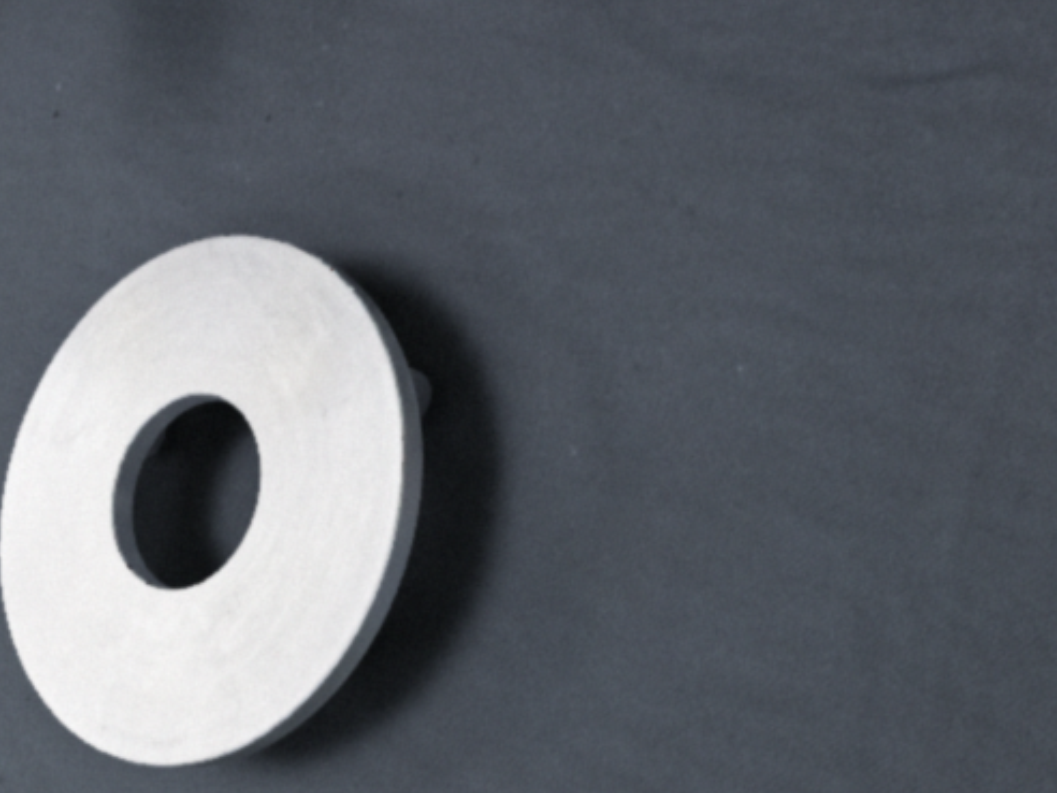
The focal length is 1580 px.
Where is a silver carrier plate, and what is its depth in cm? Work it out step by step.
Location: (134, 658)
Edges: (125, 760), (296, 247)
Size in the image = √((296 − 125)² + (760 − 247)²) = 541 px
Physical size ≈ 13.5 cm
Depth = focal length × physical size / size in the image = 1580 × 13.5 / 541 = 39.4 cm
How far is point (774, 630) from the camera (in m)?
0.343
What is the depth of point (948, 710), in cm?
31.8
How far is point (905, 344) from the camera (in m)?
0.342
